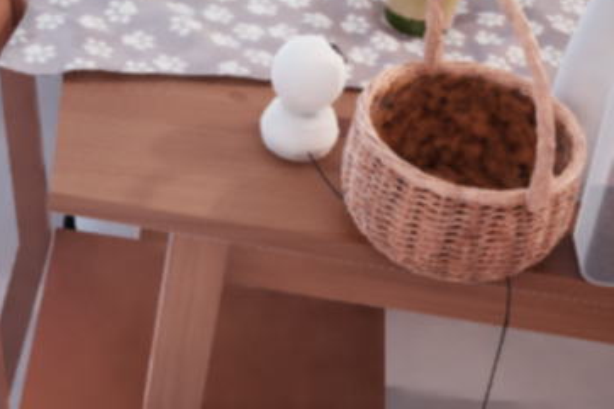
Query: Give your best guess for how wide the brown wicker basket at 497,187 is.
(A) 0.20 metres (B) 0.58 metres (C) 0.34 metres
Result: (A) 0.20 metres
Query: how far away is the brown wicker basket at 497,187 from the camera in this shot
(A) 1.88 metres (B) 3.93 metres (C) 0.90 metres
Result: (A) 1.88 metres
